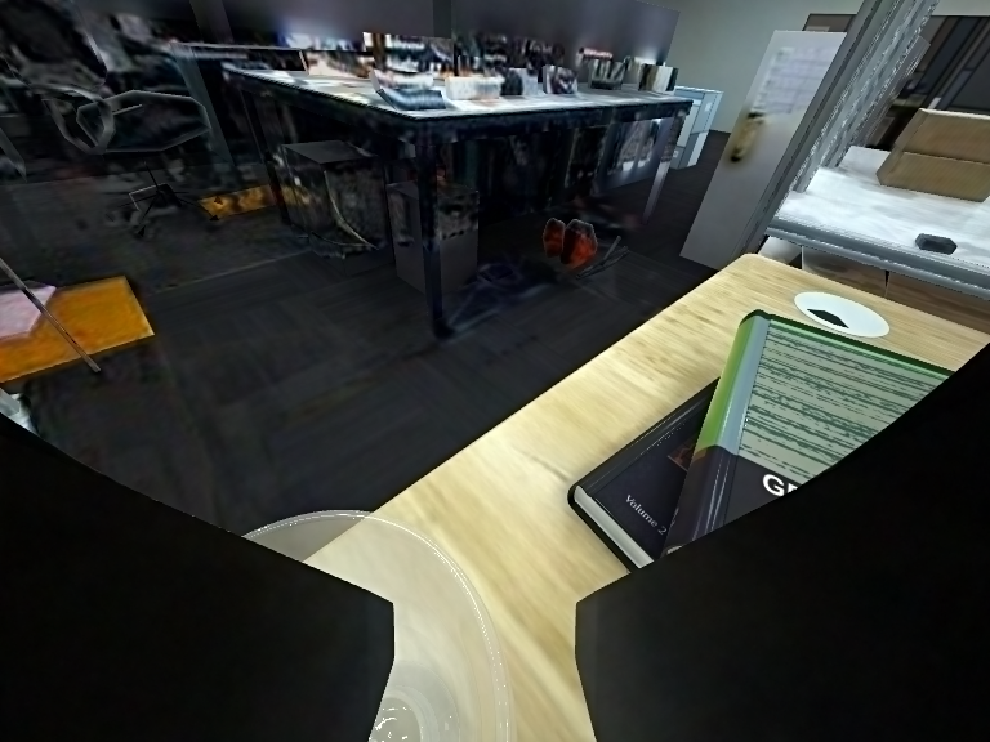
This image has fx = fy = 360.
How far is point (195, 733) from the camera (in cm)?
2.5
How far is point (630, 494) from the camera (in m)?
0.211
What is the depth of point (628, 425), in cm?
28.6
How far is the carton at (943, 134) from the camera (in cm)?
82.0
